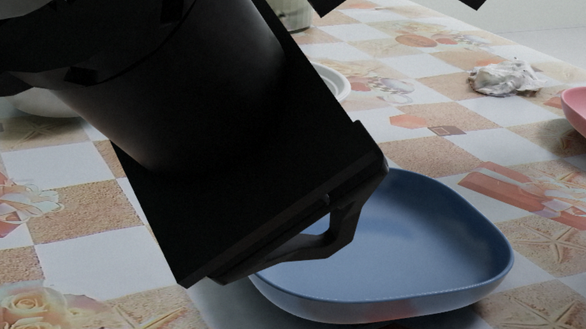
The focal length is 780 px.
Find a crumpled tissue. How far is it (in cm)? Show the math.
Location: (508, 84)
Edges: (468, 79), (537, 75)
Span in pixels = sqrt((537 - 468)**2 + (79 - 75)**2) = 69 px
Real span ~ 6.4 cm
Distance from the camera = focal length * real span / span in pixels = 780 * 6.4 / 69 = 72.3 cm
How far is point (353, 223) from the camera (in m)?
0.293
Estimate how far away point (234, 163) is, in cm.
22.5
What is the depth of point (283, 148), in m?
0.221
